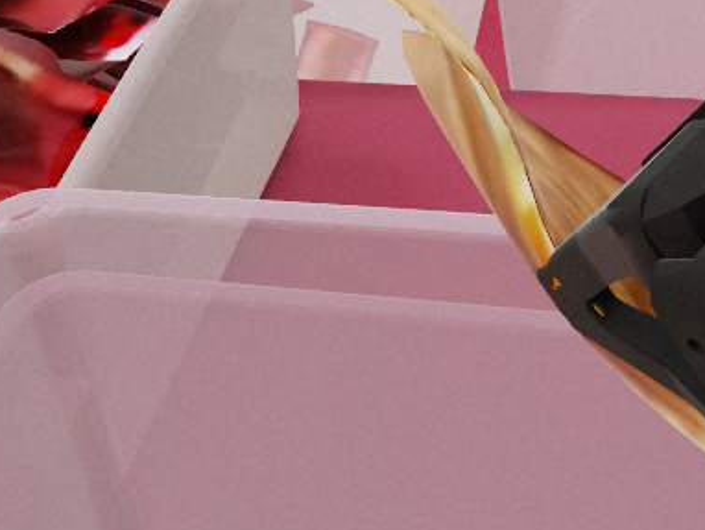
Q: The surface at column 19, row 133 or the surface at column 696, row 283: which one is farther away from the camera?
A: the surface at column 19, row 133
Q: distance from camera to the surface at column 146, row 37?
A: 622 mm
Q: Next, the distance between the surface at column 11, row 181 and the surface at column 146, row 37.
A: 77 mm
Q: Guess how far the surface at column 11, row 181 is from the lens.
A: 584 mm
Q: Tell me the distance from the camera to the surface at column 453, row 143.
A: 316 mm
